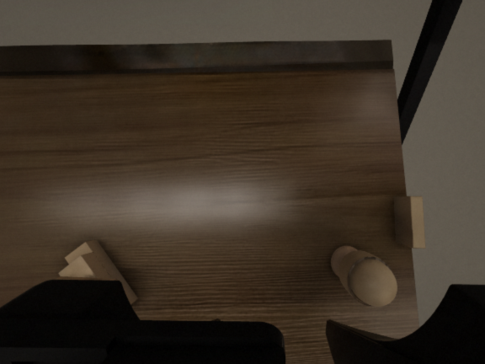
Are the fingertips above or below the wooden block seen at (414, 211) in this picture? The fingertips appear below the wooden block seen at (414, 211) in the picture.
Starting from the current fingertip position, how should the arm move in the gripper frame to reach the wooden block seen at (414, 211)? 16.8 cm right, 4.2 cm up and 10.4 cm forward, relative to the hand.
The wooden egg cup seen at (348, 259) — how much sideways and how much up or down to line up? Move 8.0 cm right and 0.2 cm up to align with the wooden egg cup seen at (348, 259).
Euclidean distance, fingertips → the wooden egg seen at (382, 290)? I estimate 10.3 cm.
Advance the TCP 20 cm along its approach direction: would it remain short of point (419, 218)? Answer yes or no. no
